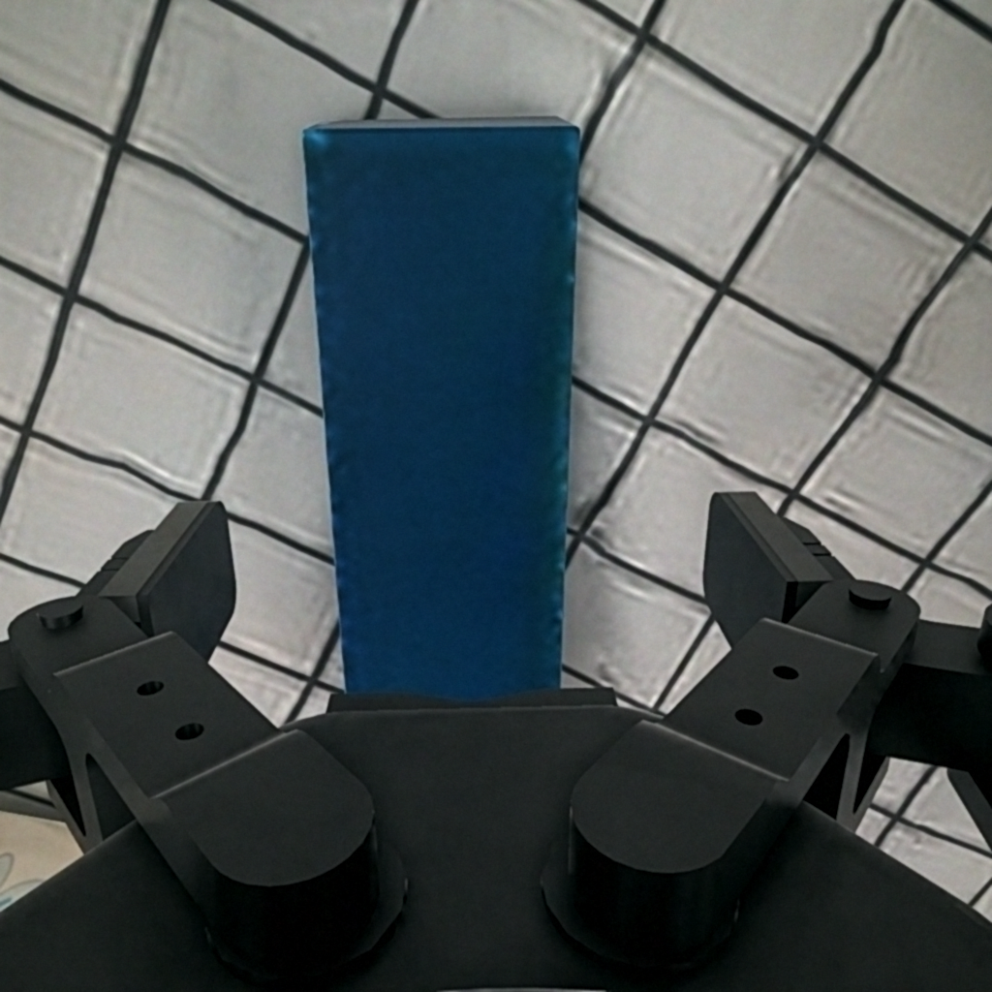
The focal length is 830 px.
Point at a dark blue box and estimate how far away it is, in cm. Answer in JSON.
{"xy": [477, 275], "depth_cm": 16.8}
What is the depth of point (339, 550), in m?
0.189
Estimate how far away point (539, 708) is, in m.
0.087
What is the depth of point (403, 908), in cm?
6.3
